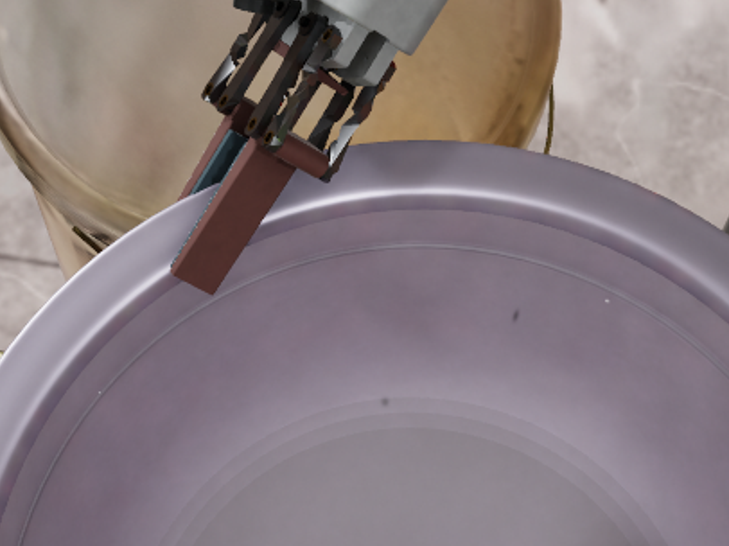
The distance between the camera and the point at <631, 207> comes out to 82 cm.
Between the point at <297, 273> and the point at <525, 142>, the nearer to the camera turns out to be the point at <297, 273>.
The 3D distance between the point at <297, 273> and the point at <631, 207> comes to 15 cm.
